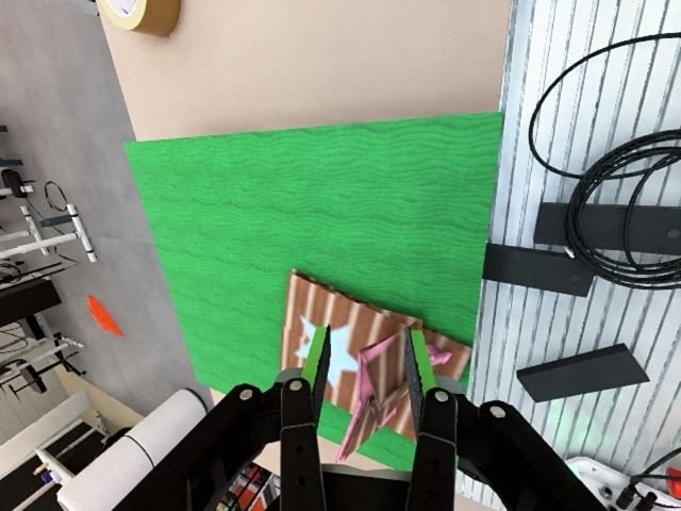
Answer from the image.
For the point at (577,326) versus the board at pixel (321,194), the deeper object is the point at (577,326).
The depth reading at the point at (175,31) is 432 mm.
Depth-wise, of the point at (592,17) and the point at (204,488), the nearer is the point at (204,488).
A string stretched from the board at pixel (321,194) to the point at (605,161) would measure 343 mm.
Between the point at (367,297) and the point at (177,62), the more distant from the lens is the point at (177,62).
